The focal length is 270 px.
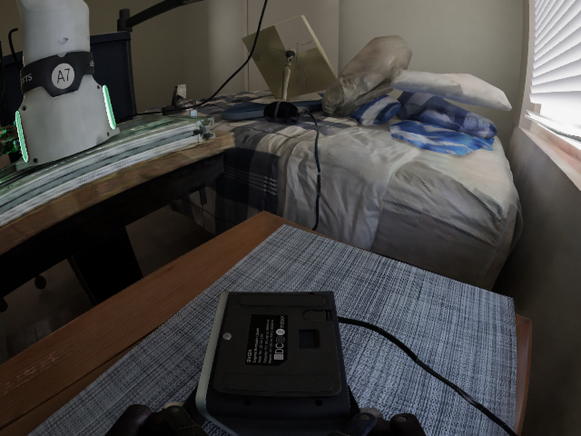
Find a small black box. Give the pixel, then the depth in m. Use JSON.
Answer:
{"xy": [273, 367], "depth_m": 0.137}

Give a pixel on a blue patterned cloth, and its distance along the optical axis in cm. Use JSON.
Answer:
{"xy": [452, 143], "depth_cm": 73.7}

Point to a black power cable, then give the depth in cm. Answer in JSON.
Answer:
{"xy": [396, 341], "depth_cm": 16.0}

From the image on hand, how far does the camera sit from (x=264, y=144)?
701 mm

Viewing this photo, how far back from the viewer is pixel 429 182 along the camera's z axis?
0.486 metres

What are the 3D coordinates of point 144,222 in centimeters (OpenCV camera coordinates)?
(-95.8, 2.7, 162.8)

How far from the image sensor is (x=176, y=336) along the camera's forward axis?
8.85 inches

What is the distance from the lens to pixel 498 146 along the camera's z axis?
33.84 inches

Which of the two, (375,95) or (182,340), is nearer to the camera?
(182,340)

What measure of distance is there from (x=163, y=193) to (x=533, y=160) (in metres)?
1.072

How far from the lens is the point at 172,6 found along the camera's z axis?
17.69 inches

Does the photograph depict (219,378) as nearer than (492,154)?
Yes

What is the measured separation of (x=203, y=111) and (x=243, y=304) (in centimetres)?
112.3

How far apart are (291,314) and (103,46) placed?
72.9 centimetres

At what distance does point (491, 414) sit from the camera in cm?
11.9

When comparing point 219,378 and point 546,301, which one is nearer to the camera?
point 219,378

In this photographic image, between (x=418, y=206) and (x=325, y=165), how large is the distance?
230 mm

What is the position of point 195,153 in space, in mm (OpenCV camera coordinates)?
(-164, -110, 445)

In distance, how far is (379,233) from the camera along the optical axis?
57.8cm

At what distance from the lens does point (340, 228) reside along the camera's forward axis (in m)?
0.600
